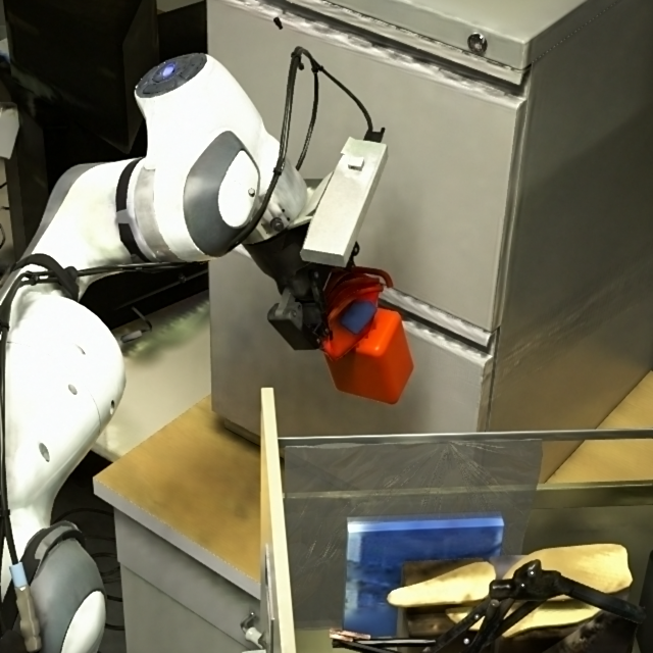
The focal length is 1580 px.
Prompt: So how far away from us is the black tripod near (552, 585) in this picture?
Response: 4.4 feet

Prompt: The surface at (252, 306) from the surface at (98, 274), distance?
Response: 1.6 feet

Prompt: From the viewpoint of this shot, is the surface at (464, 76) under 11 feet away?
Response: yes

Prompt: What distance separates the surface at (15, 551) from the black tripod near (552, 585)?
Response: 1.7 feet

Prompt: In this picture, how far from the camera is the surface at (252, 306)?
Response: 6.0 feet

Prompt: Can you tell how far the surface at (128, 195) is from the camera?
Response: 4.3 feet

